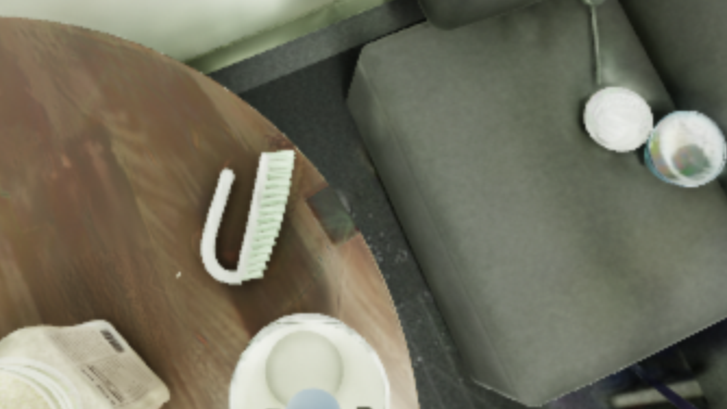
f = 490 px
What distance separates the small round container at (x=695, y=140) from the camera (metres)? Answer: About 1.28 metres
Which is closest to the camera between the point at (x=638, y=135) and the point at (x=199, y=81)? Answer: The point at (x=199, y=81)
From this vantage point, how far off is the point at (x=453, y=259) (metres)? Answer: About 1.19 metres
